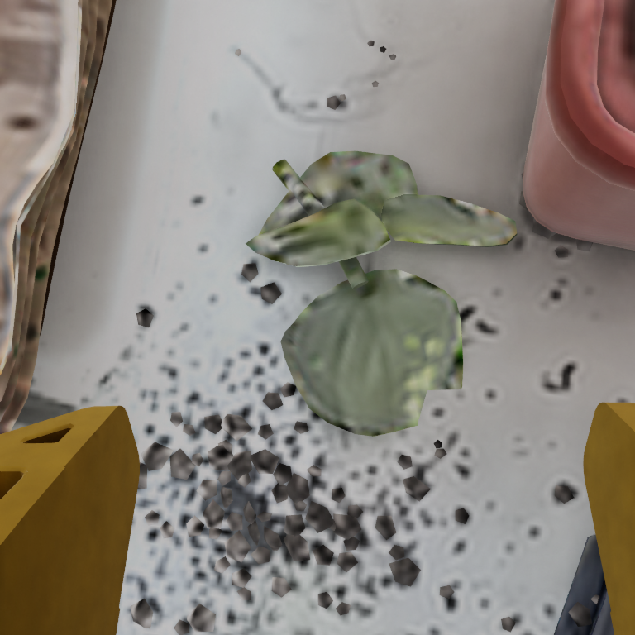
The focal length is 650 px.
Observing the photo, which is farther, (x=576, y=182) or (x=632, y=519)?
(x=576, y=182)

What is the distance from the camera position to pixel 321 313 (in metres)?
0.17

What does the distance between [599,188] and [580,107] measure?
3.3cm

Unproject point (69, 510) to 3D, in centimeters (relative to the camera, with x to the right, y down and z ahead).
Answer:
(-2.9, 2.3, 7.6)

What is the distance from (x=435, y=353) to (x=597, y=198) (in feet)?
0.20

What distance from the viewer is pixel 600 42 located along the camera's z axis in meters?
0.09

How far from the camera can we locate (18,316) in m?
0.13

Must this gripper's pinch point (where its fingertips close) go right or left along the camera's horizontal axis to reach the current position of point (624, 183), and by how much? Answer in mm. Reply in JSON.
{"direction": "right", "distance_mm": 36}

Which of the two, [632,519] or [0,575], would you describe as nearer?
[0,575]

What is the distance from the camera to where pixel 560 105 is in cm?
8.8

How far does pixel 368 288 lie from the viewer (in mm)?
171

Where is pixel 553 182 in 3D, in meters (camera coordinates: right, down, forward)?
(0.048, -0.027, 0.133)

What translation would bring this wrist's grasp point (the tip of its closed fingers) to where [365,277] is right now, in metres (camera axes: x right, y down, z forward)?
(0.006, -0.026, 0.067)

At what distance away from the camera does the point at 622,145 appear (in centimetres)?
8.6

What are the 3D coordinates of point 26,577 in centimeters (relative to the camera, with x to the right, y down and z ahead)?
(-2.9, 2.6, 6.5)

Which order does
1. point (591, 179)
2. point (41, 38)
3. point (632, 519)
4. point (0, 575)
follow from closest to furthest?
point (0, 575), point (632, 519), point (591, 179), point (41, 38)

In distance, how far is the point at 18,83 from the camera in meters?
0.14

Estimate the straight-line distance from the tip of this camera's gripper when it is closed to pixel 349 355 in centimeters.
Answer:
7.0

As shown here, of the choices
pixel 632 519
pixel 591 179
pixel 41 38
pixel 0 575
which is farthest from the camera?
pixel 41 38

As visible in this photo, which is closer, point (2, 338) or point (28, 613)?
point (28, 613)

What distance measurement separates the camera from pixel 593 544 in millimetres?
159

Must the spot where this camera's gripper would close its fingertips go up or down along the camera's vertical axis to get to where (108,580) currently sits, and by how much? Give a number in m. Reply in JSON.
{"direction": "down", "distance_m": 0.020}

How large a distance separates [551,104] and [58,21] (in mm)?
105

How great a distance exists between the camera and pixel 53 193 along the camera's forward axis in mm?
142

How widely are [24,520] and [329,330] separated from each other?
11.1 centimetres

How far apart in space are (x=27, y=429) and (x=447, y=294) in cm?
11.1
